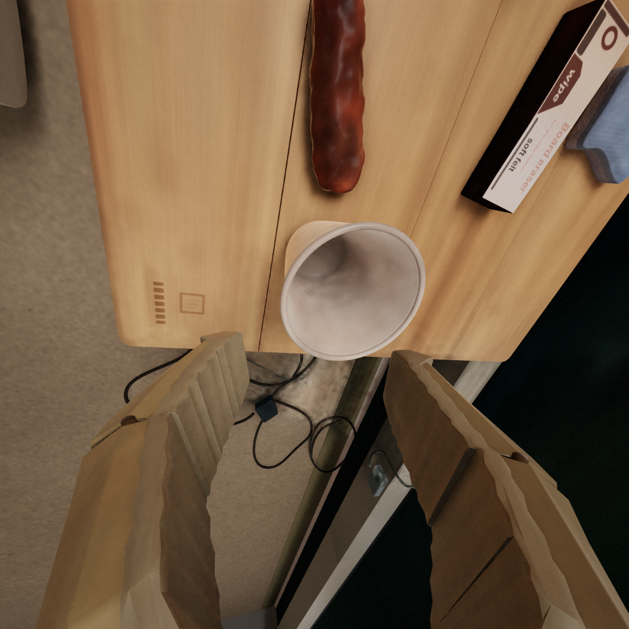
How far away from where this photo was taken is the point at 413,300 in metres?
0.19

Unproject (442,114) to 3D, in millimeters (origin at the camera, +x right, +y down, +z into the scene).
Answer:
(121, -189, 240)

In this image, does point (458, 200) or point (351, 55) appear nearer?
point (351, 55)

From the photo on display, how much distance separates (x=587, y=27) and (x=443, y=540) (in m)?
0.37

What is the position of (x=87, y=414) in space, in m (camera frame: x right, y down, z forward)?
(-0.758, 0.333, 0.848)

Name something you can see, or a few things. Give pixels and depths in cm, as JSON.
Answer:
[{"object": "whitish cup", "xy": [330, 319], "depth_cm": 23.4}, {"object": "reddish brown bumpy bar", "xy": [341, 97], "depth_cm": 18.9}]

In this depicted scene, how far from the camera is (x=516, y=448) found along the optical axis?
61mm

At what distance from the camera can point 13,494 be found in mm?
947

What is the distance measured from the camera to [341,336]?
0.22 m

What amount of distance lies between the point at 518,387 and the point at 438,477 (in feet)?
2.21

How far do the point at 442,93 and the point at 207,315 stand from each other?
0.32 m

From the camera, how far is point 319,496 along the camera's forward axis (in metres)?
1.53

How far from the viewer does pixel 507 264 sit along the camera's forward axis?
354mm

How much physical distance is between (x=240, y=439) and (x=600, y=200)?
1241 millimetres

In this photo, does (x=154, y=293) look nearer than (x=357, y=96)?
No

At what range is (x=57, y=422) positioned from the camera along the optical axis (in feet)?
2.75

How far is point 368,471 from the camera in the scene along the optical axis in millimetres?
881

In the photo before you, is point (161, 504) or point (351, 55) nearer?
point (161, 504)
